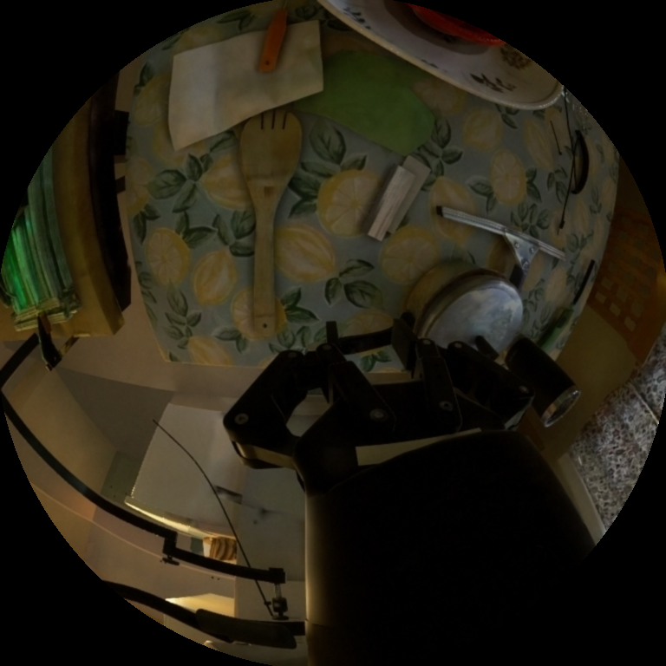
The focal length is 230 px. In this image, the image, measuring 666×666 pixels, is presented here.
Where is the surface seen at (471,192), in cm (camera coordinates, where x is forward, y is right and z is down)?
(21.8, 17.2, -17.5)

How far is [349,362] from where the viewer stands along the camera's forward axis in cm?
10.2

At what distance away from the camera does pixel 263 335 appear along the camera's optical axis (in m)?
0.307

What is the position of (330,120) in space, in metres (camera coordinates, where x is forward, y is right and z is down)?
(0.171, -0.002, -0.222)

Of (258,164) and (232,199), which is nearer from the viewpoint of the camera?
(258,164)

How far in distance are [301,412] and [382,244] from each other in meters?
1.375

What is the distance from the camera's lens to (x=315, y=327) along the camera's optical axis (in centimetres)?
31.7

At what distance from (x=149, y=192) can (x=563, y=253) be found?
63.8cm

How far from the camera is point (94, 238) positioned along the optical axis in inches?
6.42

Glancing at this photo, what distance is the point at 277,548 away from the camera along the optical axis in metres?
0.738

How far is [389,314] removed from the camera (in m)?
0.313

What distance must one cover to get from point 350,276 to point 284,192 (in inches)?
4.99

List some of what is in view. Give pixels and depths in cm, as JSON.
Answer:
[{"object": "white paper", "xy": [191, 109], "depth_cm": 13.5}, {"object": "green mat", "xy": [401, 117], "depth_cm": 16.7}, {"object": "wooden spatula", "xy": [267, 153], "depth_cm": 18.5}, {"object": "chair", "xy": [590, 300], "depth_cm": 37.6}, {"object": "flat rectangular card", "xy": [421, 173], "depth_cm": 20.6}]

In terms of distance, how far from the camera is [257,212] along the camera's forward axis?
0.218 meters

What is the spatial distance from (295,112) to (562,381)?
506 millimetres

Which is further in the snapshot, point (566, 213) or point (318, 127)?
point (566, 213)

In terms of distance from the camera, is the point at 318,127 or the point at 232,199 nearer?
the point at 318,127

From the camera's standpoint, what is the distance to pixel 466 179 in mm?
209
